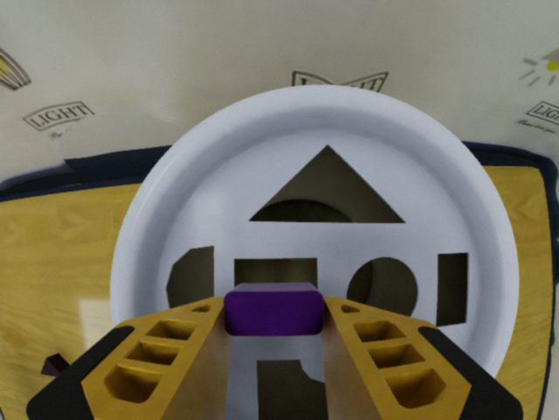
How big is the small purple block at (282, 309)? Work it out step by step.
Real size ~ 2.9 cm
Edge pixels: (223, 309), (324, 309)
Size in pixels = 324 - 223 = 101 px
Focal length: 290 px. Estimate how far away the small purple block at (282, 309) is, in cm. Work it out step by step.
Distance from the camera = focal length * real size / size in pixels = 290 * 2.9 / 101 = 8.3 cm
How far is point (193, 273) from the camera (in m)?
0.20
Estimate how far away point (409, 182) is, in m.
0.12
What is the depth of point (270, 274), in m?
0.31
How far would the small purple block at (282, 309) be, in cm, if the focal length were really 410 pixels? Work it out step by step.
Distance from the camera = focal length * real size / size in pixels = 410 * 2.9 / 101 = 11.8 cm
